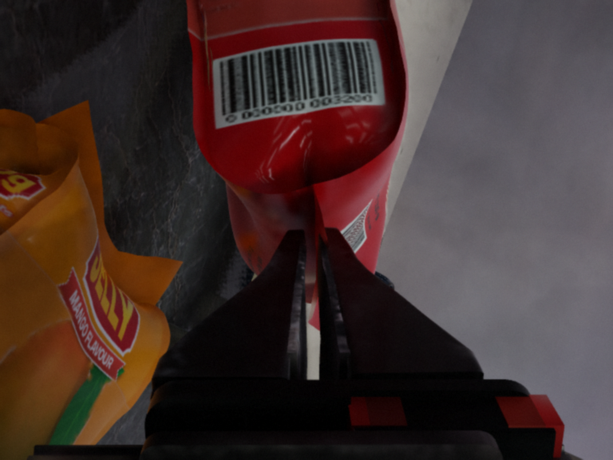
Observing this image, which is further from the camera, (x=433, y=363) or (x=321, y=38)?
(x=321, y=38)

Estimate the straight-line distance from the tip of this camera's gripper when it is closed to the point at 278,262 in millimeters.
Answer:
30

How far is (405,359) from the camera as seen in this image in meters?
0.118

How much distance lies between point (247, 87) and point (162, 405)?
0.099m

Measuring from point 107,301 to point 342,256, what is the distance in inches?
5.27

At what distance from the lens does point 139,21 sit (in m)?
0.309

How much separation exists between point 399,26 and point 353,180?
0.205 feet

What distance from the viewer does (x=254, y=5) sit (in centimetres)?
18.9

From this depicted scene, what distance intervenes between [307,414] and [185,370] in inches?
0.87

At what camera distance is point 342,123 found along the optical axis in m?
0.181

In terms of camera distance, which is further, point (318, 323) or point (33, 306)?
point (318, 323)

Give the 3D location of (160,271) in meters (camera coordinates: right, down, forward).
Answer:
(-0.067, 0.019, 0.321)

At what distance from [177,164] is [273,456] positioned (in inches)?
11.74

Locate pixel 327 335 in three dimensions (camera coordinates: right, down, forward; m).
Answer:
(0.005, 0.023, 0.151)

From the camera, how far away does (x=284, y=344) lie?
124 mm

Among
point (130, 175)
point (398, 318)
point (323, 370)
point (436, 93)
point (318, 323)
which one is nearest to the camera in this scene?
point (398, 318)

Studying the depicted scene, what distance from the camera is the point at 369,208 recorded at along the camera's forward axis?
230 millimetres

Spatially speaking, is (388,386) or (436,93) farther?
(436,93)

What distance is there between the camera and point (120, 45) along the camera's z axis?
304mm

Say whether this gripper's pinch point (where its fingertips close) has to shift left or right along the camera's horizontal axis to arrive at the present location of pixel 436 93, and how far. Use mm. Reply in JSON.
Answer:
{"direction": "right", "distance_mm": 102}

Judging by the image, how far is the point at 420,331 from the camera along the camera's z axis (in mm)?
128

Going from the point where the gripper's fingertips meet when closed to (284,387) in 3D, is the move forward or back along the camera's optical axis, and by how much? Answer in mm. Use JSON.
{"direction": "back", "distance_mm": 82}

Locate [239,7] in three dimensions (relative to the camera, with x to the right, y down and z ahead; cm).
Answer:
(-1.8, -6.0, 18.9)

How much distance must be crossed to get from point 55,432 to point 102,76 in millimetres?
146

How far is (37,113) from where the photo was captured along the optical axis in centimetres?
27.3

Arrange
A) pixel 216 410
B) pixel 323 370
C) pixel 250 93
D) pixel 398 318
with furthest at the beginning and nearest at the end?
pixel 250 93
pixel 323 370
pixel 398 318
pixel 216 410

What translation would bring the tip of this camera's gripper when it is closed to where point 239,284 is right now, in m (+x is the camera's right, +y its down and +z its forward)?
(-0.052, 0.026, 0.323)
